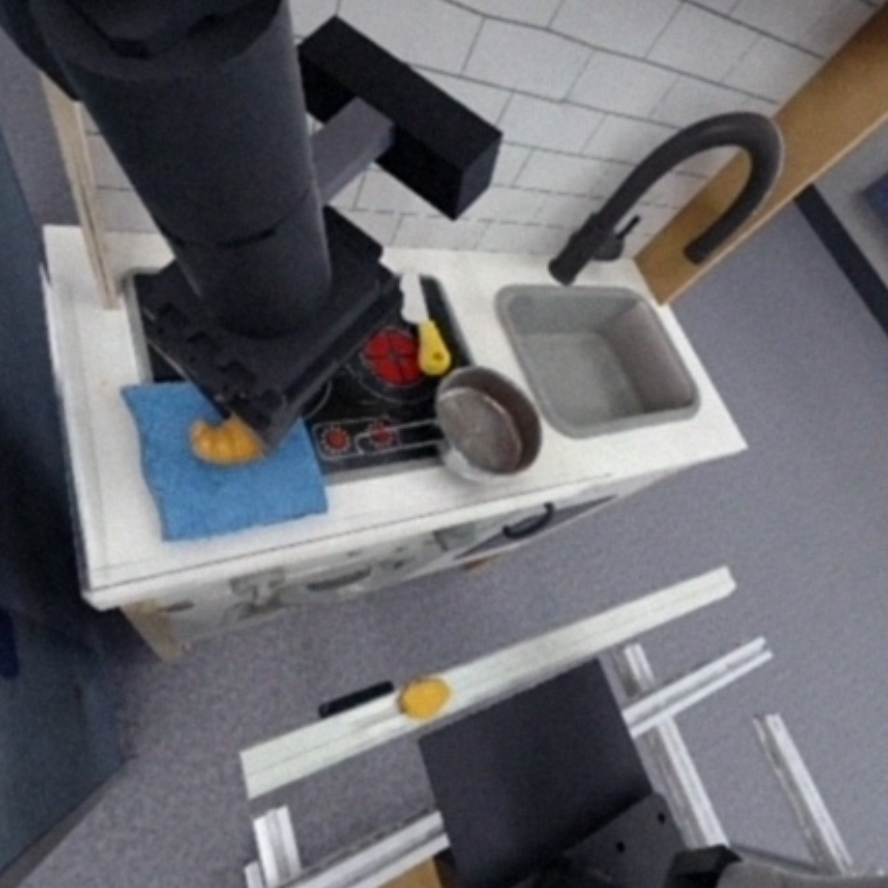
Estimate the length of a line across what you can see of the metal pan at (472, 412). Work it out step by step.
Actual span ≈ 8.3 cm
Edges: (443, 461), (465, 366)
Apparent span = √((465 - 443)² + (461 - 366)²) = 98 px
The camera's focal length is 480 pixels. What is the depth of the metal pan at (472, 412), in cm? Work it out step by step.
Depth = focal length × actual span / apparent span = 480 × 8.3 / 98 = 40.7 cm
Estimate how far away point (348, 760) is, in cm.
87.5
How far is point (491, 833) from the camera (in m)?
0.30
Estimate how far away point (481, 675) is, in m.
0.34
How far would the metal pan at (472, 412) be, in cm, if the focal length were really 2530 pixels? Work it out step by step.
Depth = focal length × actual span / apparent span = 2530 × 8.3 / 98 = 214.3 cm
